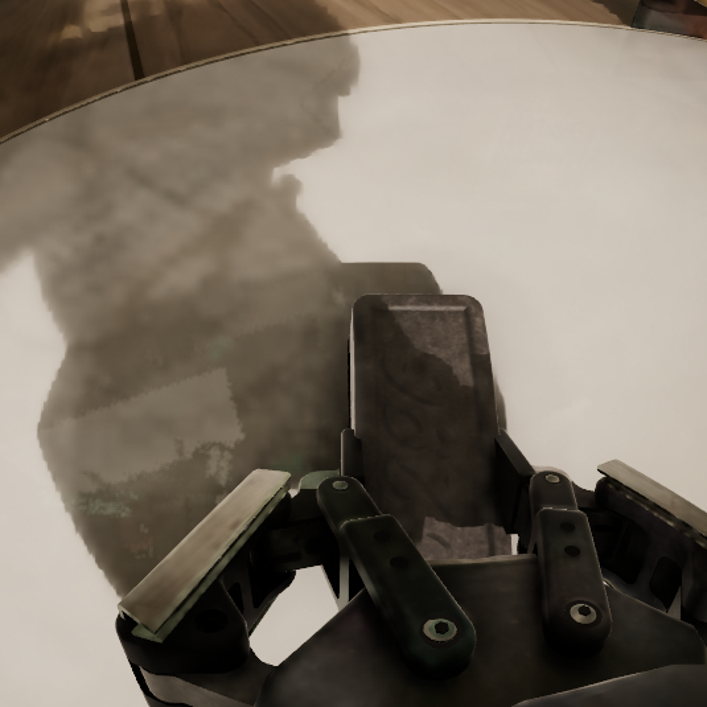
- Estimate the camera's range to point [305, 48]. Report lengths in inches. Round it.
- 13 in
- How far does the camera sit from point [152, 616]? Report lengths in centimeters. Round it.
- 7 cm
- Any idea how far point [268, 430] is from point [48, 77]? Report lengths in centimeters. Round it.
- 42 cm
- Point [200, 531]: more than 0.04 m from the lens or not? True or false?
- true
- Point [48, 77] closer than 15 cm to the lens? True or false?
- false
